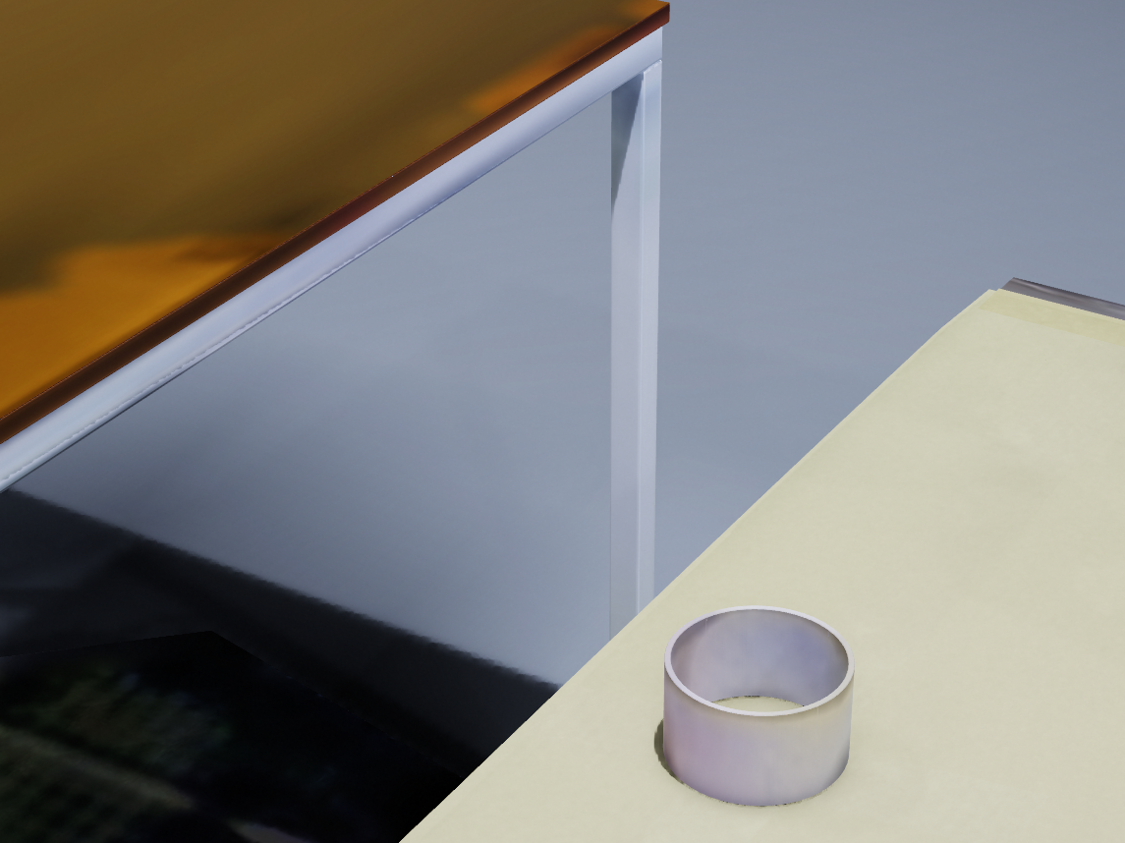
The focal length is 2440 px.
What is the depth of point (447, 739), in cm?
247.8
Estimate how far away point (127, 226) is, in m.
1.537
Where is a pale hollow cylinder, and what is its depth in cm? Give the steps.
Pixel: (799, 766)
Edges: (663, 703), (851, 707)
Apparent span = √((851 - 663)² + (707 - 703)²) = 188 px
Actual span ≈ 8.1 cm
Distance = focal length × actual span / apparent span = 2440 × 8.1 / 188 = 105.1 cm
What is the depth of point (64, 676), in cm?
246.6
